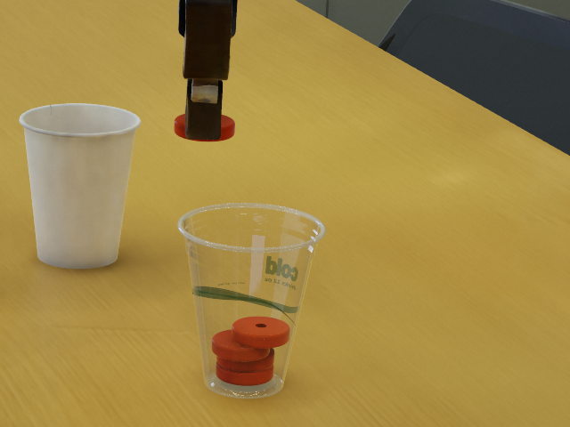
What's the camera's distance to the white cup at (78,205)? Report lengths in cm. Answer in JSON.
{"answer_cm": 160}
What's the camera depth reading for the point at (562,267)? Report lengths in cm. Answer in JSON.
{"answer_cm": 168}
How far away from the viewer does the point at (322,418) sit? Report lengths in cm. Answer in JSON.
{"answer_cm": 136}
